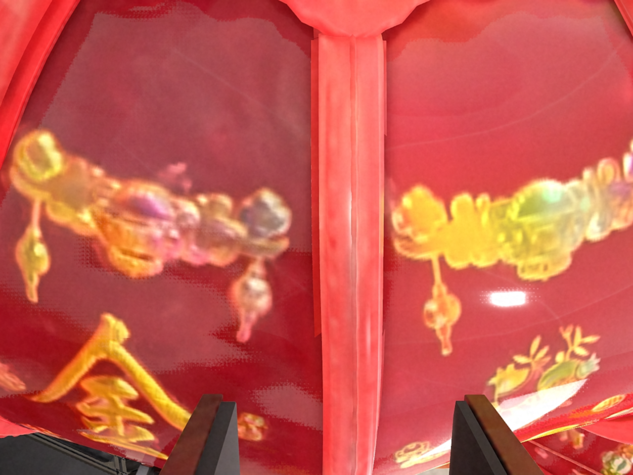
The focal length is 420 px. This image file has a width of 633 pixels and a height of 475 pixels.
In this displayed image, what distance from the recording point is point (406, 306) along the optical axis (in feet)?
0.371

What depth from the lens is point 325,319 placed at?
10.5cm

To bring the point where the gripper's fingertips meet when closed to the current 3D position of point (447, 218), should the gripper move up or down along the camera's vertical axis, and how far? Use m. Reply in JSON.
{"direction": "up", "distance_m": 0.049}

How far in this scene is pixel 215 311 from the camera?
0.117 metres

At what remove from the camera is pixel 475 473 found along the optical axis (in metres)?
0.074

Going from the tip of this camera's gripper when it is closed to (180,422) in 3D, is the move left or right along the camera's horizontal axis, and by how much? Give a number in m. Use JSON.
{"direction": "left", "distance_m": 0.050}

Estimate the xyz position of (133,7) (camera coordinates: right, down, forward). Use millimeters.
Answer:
(-49, -62, 113)

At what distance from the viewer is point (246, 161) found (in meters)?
0.111

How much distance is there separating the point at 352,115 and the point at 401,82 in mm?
25

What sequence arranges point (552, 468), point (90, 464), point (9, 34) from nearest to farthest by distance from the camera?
point (9, 34) < point (552, 468) < point (90, 464)

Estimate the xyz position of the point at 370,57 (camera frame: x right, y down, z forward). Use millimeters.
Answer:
(12, -41, 96)

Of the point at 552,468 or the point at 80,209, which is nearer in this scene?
the point at 80,209

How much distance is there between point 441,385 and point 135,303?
0.093 meters

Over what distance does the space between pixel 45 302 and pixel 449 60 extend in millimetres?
134

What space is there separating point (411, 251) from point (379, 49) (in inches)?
1.96

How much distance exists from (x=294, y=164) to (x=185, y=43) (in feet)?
0.143

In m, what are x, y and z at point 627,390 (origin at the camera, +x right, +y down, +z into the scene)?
(0.109, 0.054, 0.148)

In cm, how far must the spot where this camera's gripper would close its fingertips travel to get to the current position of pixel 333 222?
4.8

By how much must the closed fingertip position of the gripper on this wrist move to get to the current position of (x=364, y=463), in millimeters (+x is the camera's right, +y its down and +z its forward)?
(8, 18, 27)

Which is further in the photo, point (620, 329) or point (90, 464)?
point (90, 464)

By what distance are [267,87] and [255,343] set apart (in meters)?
0.070

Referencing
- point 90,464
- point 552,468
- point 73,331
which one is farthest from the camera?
point 90,464

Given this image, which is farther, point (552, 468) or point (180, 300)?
point (552, 468)

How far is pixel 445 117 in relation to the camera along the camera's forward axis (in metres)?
0.110

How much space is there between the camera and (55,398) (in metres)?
0.143

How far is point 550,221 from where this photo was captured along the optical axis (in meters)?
0.112

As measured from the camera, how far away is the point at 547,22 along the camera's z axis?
0.115 metres
